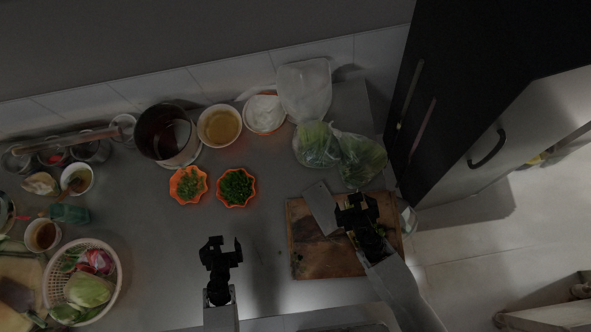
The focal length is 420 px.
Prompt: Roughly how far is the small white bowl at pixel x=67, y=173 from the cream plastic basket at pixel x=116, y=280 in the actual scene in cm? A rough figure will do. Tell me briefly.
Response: About 50 cm.

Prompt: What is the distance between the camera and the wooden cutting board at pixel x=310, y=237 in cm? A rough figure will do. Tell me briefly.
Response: 156 cm from the camera.

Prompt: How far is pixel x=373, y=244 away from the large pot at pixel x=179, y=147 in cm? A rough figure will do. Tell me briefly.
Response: They're about 97 cm apart.

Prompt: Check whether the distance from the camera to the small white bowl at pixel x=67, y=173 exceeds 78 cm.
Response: yes

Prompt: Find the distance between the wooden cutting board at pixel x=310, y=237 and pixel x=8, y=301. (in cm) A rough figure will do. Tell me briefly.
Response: ~119 cm

